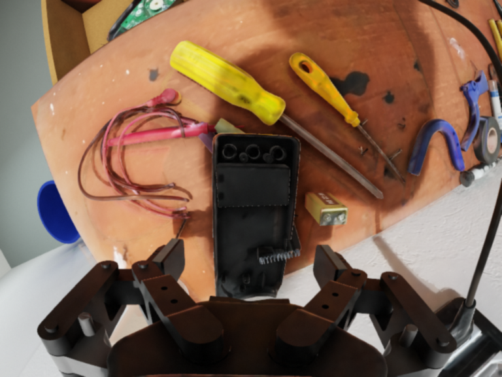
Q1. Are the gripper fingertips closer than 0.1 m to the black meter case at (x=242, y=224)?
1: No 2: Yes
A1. 2

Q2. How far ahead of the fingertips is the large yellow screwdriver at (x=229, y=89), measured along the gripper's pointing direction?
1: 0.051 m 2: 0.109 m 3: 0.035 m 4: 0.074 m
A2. 3

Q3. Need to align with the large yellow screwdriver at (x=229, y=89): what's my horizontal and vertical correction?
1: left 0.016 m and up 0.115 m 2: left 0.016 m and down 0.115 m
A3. 1

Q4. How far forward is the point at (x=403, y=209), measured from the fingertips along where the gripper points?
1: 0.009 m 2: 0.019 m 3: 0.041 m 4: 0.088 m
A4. 4

